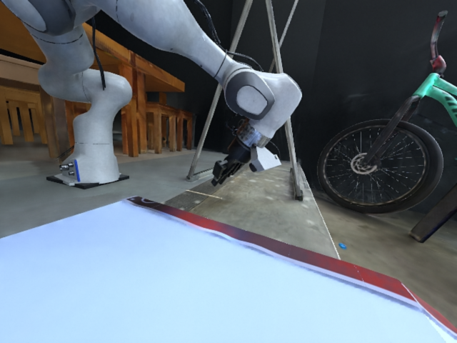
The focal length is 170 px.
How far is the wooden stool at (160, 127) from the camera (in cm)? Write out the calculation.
Real size: about 44.4 cm
Endpoints: (160, 102), (160, 153)
Size in the image = 153 - 102 = 51 px
Distance = focal length * real size / size in the image = 170 * 44.4 / 51 = 148.0 cm
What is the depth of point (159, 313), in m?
0.195
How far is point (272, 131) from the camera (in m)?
0.427
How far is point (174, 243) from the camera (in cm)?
31.9
